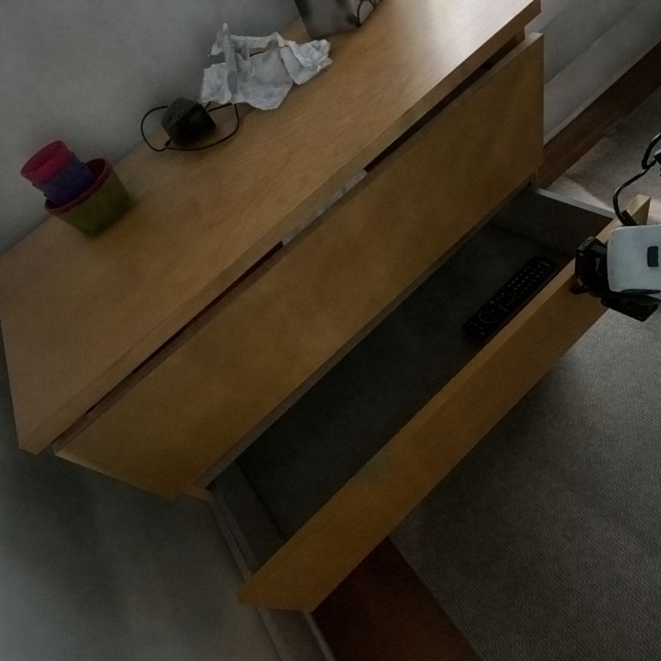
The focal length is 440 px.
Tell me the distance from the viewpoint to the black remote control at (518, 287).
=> around 82.2 centimeters
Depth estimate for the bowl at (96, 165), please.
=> around 70.1 centimeters
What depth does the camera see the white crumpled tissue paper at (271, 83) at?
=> around 70.4 centimeters
